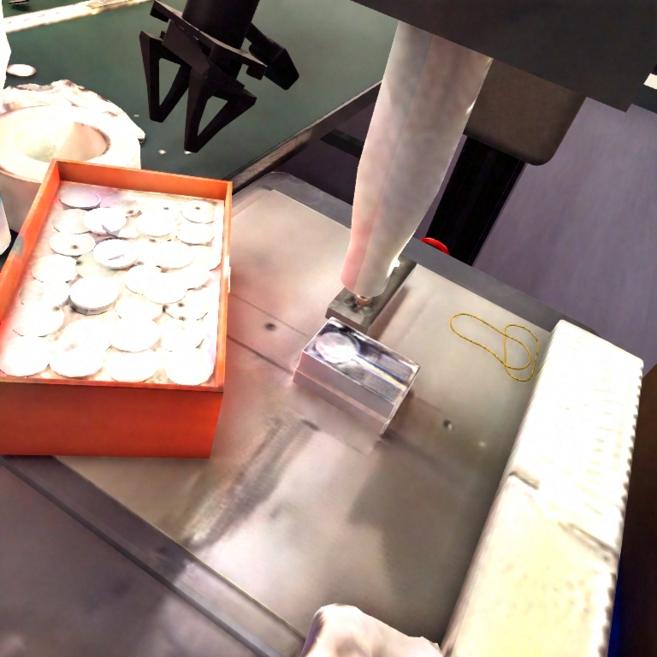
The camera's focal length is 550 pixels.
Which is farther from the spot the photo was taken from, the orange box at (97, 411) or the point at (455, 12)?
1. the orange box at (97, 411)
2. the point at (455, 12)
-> 1
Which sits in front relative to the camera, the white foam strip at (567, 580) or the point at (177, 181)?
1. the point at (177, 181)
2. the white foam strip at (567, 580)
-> 2
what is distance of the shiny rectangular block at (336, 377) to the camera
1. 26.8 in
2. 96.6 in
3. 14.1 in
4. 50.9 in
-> 3
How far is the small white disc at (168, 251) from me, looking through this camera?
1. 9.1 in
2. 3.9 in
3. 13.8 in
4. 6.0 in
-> 3
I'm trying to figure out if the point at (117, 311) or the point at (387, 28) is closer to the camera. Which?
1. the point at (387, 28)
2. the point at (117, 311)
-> 2
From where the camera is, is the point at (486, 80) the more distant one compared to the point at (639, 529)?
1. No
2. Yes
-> 1
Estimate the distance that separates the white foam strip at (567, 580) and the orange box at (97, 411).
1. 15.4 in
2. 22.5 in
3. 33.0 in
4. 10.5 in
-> 4
